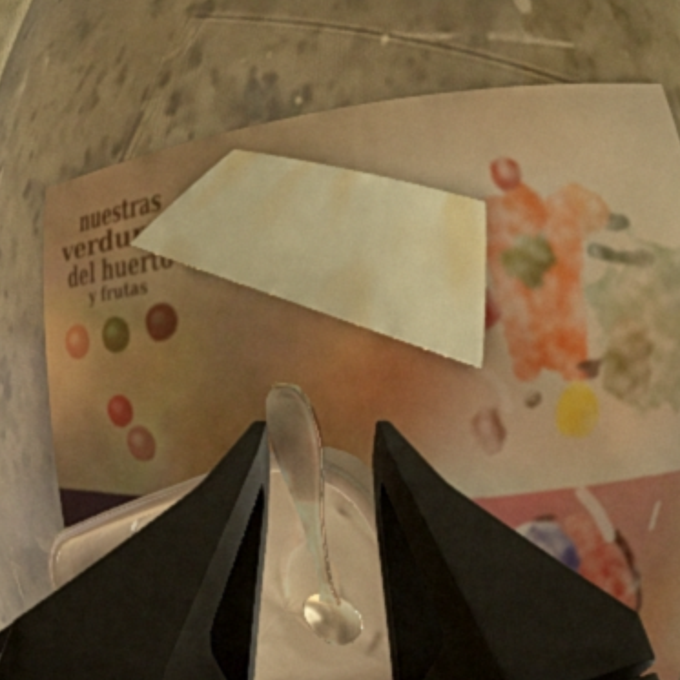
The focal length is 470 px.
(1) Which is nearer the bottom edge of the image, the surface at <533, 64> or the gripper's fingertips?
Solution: the gripper's fingertips
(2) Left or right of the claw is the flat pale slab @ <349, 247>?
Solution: right
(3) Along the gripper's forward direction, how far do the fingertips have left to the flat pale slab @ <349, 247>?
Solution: 7.5cm
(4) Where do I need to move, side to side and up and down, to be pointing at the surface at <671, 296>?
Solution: right by 12.8cm, up by 2.0cm
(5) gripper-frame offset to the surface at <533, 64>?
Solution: right by 8.6cm, up by 9.3cm, forward by 10.2cm
